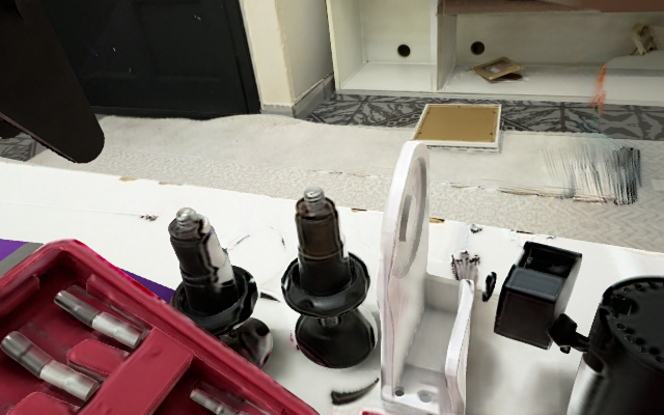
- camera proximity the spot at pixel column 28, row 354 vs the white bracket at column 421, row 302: spot at pixel column 28, row 354
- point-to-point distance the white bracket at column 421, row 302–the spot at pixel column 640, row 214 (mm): 1058
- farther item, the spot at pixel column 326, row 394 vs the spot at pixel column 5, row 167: spot at pixel column 5, row 167
